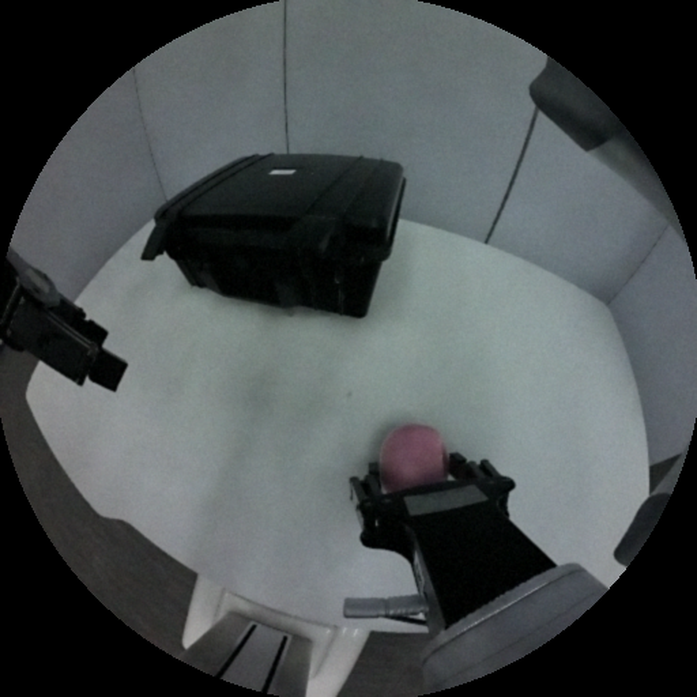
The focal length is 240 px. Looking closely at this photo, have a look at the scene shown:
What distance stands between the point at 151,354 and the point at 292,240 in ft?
0.799

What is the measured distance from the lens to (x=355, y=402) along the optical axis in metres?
0.222

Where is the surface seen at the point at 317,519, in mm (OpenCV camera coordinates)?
(-25, 139, 165)

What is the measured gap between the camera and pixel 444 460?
0.174 m

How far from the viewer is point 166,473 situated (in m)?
0.168

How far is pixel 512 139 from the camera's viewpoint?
0.721 feet

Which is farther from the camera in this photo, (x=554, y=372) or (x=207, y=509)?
(x=554, y=372)

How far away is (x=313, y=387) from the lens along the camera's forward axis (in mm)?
228

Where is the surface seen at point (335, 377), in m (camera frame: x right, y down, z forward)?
(-0.012, 0.028, 0.235)

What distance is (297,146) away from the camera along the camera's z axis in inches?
13.11

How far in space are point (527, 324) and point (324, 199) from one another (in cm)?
31.6

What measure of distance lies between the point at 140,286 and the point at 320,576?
466mm

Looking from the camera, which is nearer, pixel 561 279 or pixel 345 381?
pixel 345 381

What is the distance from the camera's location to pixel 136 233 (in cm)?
40.3

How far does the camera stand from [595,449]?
18.7 cm

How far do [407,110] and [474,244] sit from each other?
0.878 feet

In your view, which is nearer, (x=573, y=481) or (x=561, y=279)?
(x=573, y=481)
